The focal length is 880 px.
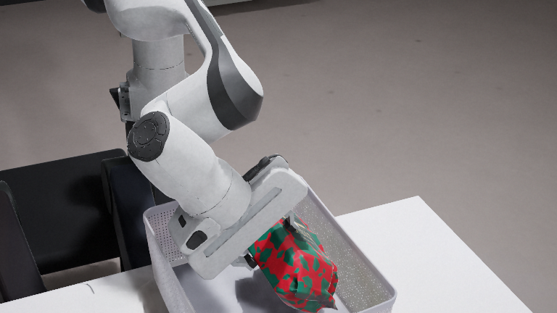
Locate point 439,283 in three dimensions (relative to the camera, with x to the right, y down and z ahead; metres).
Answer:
(0.265, 0.209, 1.441)

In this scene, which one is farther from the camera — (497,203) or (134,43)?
(497,203)

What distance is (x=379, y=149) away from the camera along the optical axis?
10.460 feet

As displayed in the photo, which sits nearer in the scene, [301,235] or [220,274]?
[301,235]

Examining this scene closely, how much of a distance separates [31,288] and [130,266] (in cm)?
19.8

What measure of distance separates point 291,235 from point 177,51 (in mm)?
723

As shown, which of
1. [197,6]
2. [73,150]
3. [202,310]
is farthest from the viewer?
[73,150]

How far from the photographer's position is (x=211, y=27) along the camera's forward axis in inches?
48.51

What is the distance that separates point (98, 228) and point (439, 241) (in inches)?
33.79

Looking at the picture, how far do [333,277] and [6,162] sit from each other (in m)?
2.039

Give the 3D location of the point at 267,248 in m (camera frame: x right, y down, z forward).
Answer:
(-0.015, 0.135, 1.292)

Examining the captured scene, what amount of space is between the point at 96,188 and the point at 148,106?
998 mm

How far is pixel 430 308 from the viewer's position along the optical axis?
1.391 m

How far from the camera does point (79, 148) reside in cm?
314.1

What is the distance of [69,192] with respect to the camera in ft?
7.047

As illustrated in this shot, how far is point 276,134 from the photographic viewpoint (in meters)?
3.257

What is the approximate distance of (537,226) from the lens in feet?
9.280

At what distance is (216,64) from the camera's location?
1.174 meters

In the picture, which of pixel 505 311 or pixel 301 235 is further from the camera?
pixel 505 311

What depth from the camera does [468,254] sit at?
4.939 feet

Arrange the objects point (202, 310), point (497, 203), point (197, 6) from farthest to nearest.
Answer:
point (497, 203) > point (202, 310) > point (197, 6)

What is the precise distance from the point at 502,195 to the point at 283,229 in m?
1.835

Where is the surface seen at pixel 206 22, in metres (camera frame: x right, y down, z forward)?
(-0.101, -0.189, 1.235)
